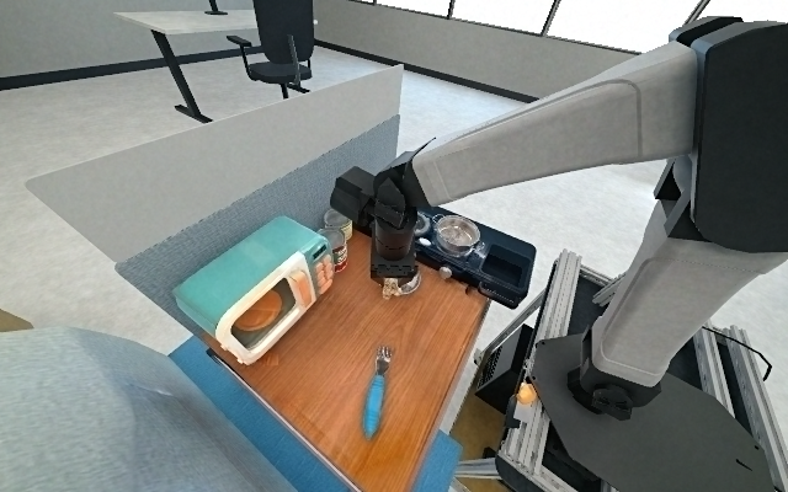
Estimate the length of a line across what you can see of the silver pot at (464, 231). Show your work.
Physical span ≈ 9.6 cm
Edge pixels: (437, 233), (479, 233)
Span in pixels = 479 - 437 = 42 px
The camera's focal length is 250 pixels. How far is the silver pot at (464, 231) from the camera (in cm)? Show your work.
Distance from the camera = focal length · physical span / span in pixels = 250 · 9.6 / 42 = 57.1 cm
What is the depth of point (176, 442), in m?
0.319
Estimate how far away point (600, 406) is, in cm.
31.5
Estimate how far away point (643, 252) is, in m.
0.217
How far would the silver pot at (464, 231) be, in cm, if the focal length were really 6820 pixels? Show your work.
Distance from the camera = focal length · physical span / span in pixels = 6820 · 9.6 / 42 = 1558.9 cm
